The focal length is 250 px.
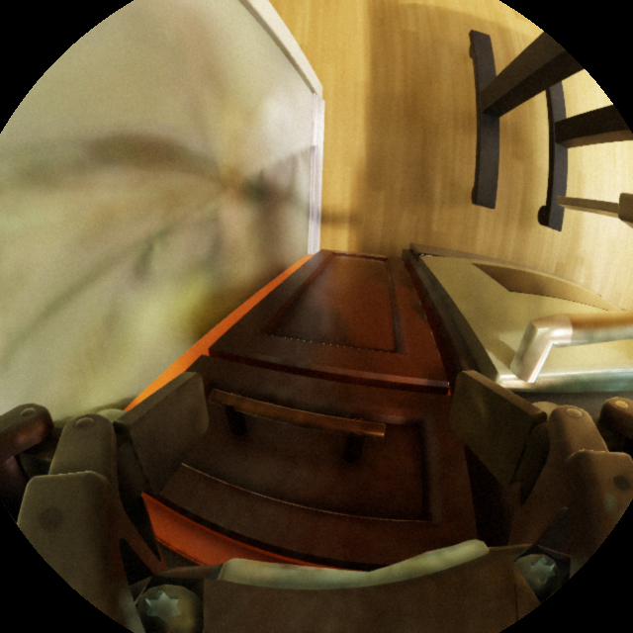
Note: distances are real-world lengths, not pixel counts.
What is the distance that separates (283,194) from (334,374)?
461mm

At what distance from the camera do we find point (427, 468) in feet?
0.439

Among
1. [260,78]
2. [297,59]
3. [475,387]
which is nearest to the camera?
[475,387]

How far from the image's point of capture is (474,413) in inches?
2.48

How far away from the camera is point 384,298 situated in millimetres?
412

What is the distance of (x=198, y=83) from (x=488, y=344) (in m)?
0.439

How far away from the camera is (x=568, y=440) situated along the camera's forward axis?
0.94 inches

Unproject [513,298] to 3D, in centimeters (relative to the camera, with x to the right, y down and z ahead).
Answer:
(30.4, -2.8, 30.4)

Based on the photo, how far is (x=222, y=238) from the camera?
1.099 ft

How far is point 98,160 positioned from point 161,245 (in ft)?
0.382

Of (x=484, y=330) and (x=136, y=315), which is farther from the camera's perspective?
(x=484, y=330)

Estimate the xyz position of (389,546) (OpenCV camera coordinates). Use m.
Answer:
(0.037, 0.118, 0.087)

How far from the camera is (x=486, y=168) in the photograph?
530 mm

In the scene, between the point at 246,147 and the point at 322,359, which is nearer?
the point at 322,359

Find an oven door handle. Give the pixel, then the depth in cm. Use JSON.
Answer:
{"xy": [524, 353], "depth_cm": 15.0}

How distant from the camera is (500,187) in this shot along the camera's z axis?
621 millimetres

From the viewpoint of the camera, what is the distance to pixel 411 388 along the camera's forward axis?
217 millimetres

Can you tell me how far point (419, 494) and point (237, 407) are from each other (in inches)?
5.03
